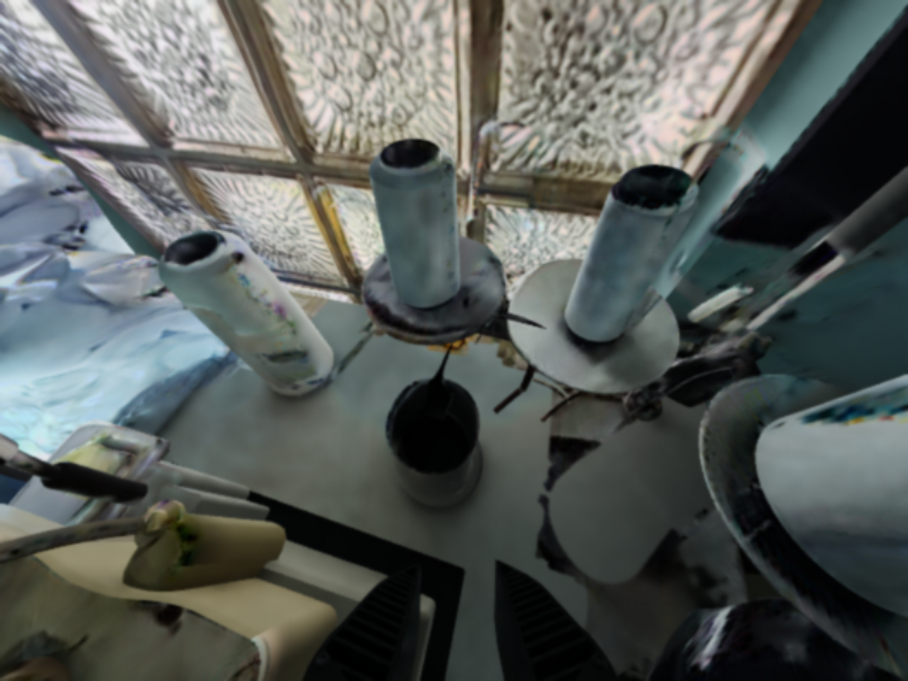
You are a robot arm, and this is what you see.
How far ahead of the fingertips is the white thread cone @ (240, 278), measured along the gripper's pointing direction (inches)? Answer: Close to 3.5 in.
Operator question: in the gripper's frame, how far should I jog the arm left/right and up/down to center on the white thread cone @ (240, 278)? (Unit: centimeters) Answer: It's 15.5 cm to the left and 15.1 cm up.
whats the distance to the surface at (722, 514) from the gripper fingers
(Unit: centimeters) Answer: It's 12.2 cm.
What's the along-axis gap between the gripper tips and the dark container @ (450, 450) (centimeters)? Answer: The dark container @ (450, 450): 17.8 cm.
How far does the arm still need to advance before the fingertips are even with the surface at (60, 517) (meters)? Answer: Something like 0.076 m.
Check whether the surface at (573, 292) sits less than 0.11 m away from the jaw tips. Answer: no
